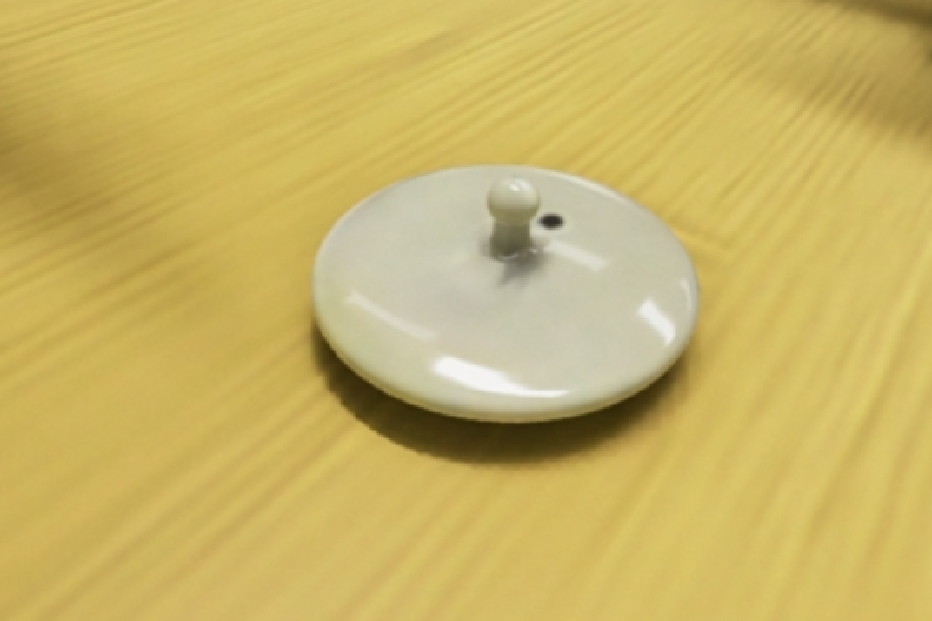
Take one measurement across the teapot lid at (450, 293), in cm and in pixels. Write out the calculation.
Physical size ≈ 5.5 cm
Edges: (311, 293), (699, 293)
Size in pixels = 699 - 311 = 388 px
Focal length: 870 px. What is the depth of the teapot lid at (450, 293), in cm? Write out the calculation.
Distance from the camera = focal length · physical size / size in pixels = 870 · 5.5 / 388 = 12.3 cm
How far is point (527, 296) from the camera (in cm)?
11.8
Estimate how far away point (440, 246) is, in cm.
12.5
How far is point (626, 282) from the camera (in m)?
0.12
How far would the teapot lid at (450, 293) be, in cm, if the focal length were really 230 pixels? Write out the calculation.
Distance from the camera = focal length · physical size / size in pixels = 230 · 5.5 / 388 = 3.3 cm
